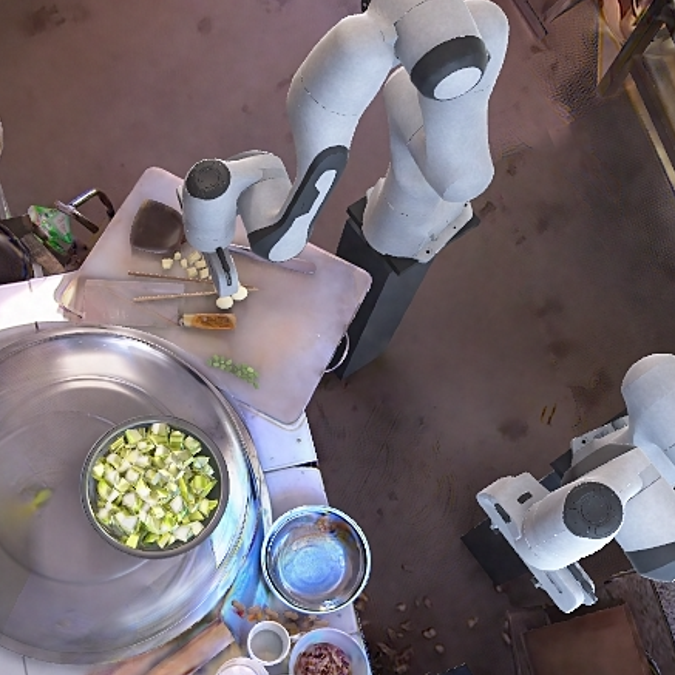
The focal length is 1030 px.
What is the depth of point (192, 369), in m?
1.867
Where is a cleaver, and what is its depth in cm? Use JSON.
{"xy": [122, 309], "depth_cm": 192.1}
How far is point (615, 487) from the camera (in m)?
1.247
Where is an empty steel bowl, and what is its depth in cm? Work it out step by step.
Pixel: (303, 555)
Opposite edges: (261, 559), (370, 559)
Span in pixels = 370 - 261 = 109 px
True span ≈ 18.7 cm
Distance = focal length × true span / span in pixels = 1030 × 18.7 / 109 = 176.7 cm
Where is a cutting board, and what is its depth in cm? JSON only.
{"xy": [291, 306], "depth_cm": 194.5}
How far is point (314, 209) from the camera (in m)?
1.561
